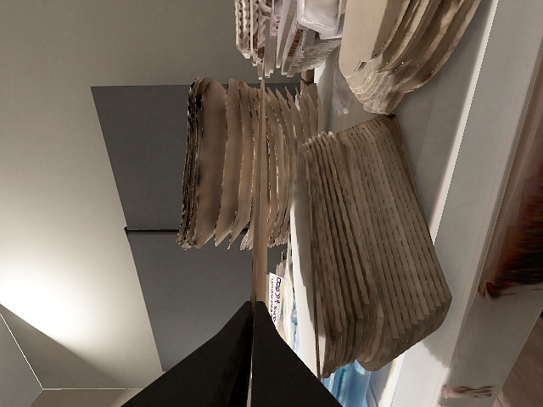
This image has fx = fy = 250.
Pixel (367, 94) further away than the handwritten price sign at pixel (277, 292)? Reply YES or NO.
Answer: NO.
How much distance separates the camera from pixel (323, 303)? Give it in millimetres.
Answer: 163
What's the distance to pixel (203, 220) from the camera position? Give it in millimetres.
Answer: 532
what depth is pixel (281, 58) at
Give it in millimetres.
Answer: 596
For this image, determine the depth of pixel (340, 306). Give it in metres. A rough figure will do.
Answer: 0.16
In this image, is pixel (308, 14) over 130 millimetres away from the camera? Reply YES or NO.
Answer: YES.
